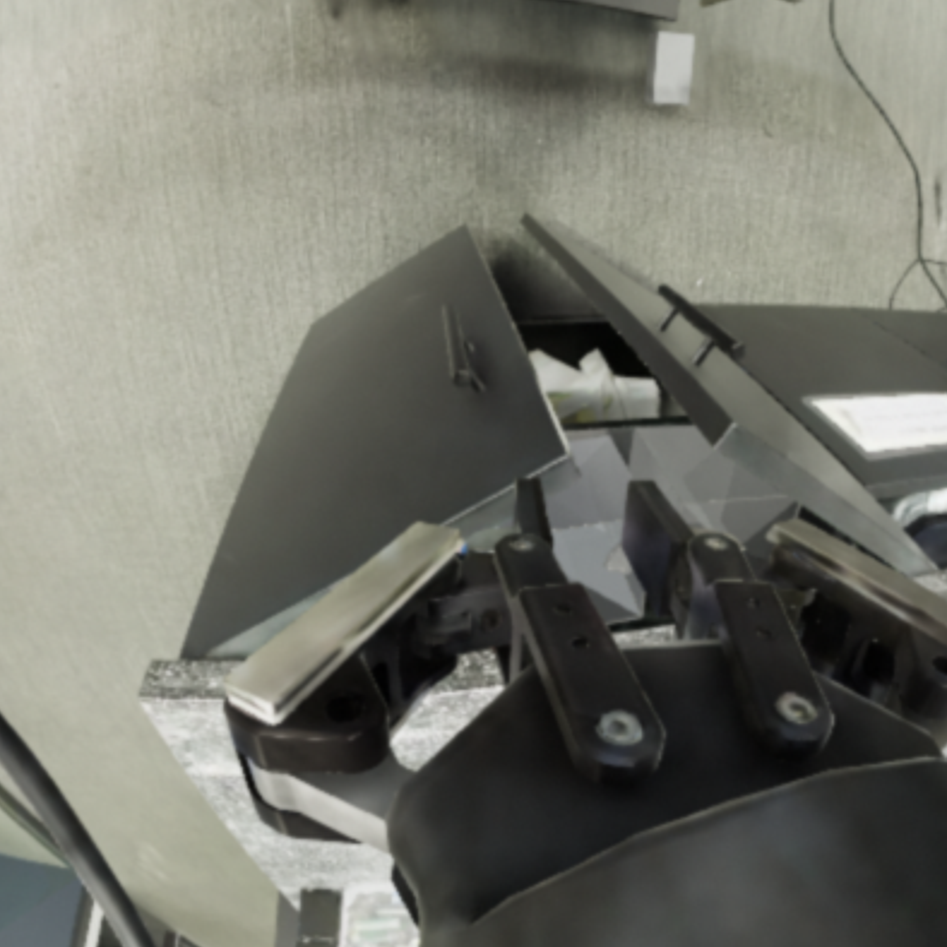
How close are the fingertips to the open cabinet door near (x=657, y=342), distance-wise? Measure in inches.
Around 11.4 inches to the open cabinet door near (x=657, y=342).
Estimate the distance between the fingertips and the spot at pixel (x=429, y=717). Measure in inches.
Estimated at 9.9 inches.
How far must I push the gripper forward so the fingertips line up with the spot at pixel (x=325, y=549)? Measure in inches.
7.5 inches more.
Is the spot at pixel (x=383, y=450) on the gripper's right or left side?
Left, as far as I can tell.
Lateral shift needed to align the end effector with the spot at pixel (x=325, y=549)? Measure in inches.
5.0 inches left to line up with the spot at pixel (x=325, y=549).
Looking down the gripper's axis, how far ahead of the tips is the spot at pixel (x=383, y=450)? Measure in inches.
The spot at pixel (x=383, y=450) is 10.7 inches ahead.
